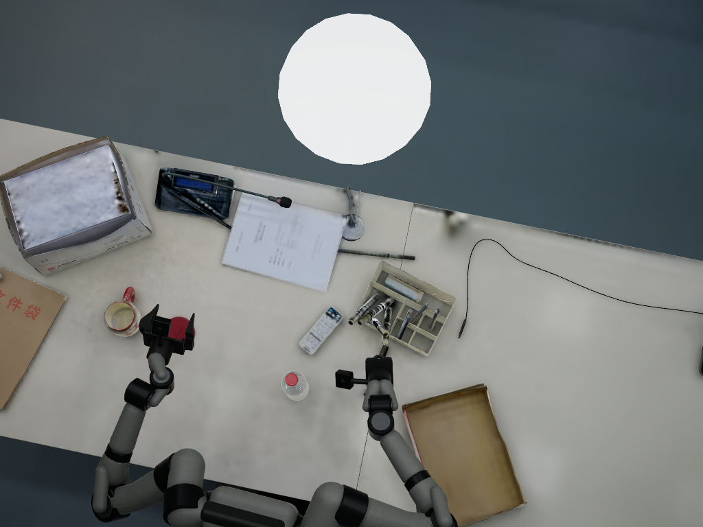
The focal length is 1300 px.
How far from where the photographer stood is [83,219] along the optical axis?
3.330m

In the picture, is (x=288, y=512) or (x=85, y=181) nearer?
(x=288, y=512)

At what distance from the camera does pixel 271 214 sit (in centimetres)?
353.8

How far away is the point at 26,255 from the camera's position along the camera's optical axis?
3378 millimetres

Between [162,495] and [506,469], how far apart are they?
3.040 feet

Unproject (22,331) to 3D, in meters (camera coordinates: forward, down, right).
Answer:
(3.494, 0.182, -0.886)

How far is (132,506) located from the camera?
307.6 centimetres

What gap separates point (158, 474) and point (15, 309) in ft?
2.528

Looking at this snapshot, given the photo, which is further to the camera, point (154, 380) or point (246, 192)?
point (246, 192)

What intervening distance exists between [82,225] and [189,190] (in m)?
0.338

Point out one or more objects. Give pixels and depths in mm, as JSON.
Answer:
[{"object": "white paper sheet", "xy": [279, 241], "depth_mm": 3522}, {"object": "clear water bottle", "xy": [303, 390], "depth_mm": 3302}]

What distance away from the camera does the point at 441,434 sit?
3421 millimetres

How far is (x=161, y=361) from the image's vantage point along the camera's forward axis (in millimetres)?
3109

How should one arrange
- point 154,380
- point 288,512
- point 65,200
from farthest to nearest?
1. point 65,200
2. point 154,380
3. point 288,512

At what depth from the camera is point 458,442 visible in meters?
3.415

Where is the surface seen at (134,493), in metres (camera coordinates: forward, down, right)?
(3.062, 0.542, -0.512)

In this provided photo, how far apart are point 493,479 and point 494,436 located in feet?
0.369

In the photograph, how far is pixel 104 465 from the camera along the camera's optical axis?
311.7 cm
